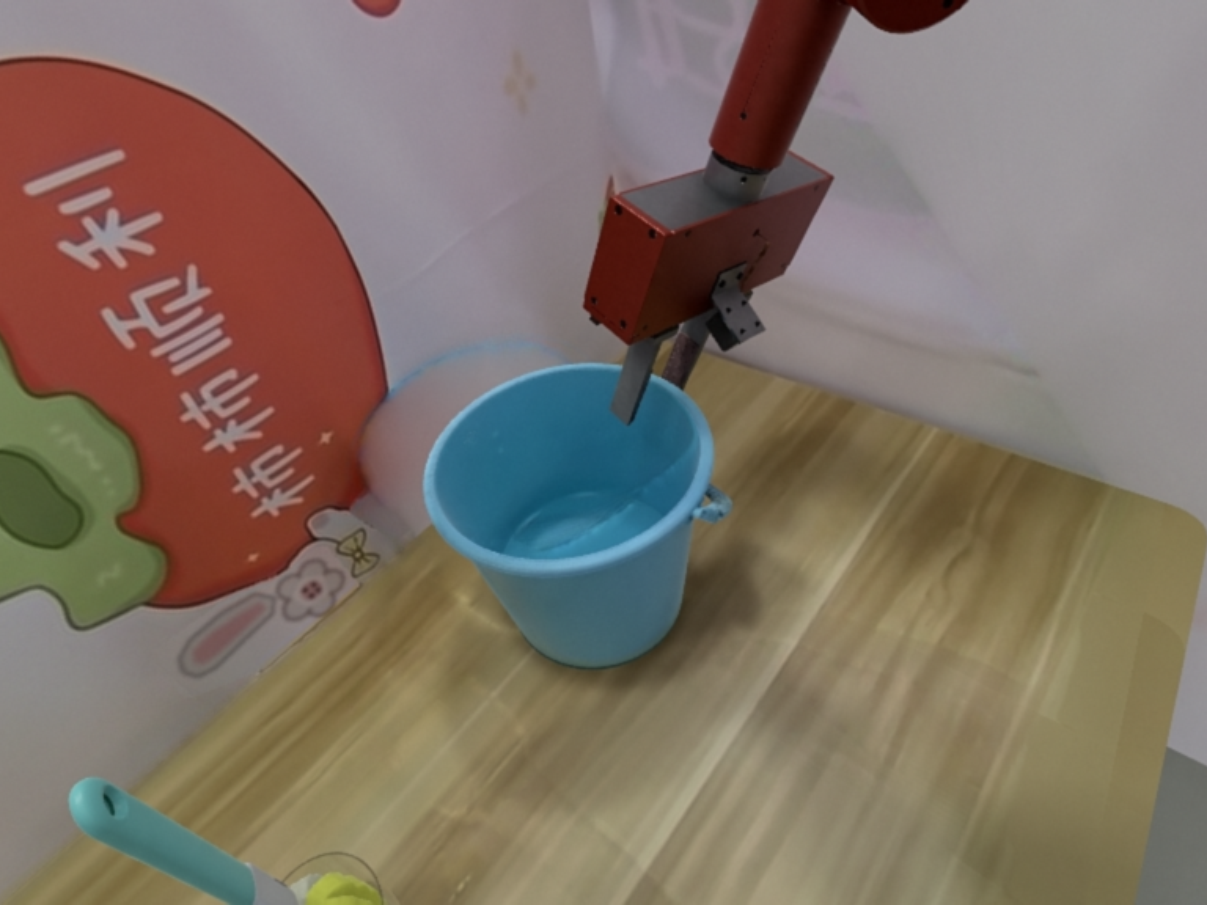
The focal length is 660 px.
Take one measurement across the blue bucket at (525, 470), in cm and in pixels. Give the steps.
True size ≈ 22.6 cm
Edges: (500, 385), (680, 608)
Apparent size = √((680 − 500)² + (608 − 385)²) = 287 px
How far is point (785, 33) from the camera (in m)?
0.31
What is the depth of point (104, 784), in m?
0.24
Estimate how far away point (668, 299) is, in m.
0.38
